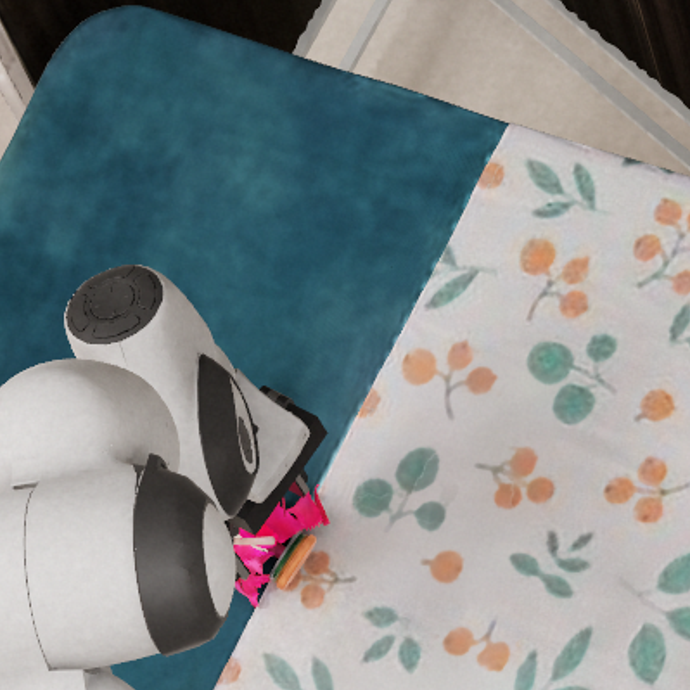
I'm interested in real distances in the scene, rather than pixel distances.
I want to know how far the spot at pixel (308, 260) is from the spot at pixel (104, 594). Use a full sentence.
From the spot at pixel (308, 260) to the spot at pixel (104, 594) it is 0.91 meters.

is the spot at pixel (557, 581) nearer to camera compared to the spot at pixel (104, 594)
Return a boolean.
False

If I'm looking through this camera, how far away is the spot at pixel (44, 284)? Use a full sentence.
The spot at pixel (44, 284) appears at a camera distance of 3.58 meters.

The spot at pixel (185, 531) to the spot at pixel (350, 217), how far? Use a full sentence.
The real-world distance between the spot at pixel (185, 531) and the spot at pixel (350, 217) is approximately 0.91 meters.

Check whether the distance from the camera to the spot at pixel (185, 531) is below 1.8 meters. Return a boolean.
False

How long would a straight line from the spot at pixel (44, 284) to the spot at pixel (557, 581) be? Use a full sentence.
From the spot at pixel (44, 284) to the spot at pixel (557, 581) it is 0.49 meters.

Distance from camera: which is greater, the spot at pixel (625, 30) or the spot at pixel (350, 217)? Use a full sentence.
Depth comparison of the spot at pixel (625, 30) and the spot at pixel (350, 217): the farther is the spot at pixel (625, 30).

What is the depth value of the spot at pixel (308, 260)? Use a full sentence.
From the viewpoint of this photo, the spot at pixel (308, 260) is 3.54 meters away.

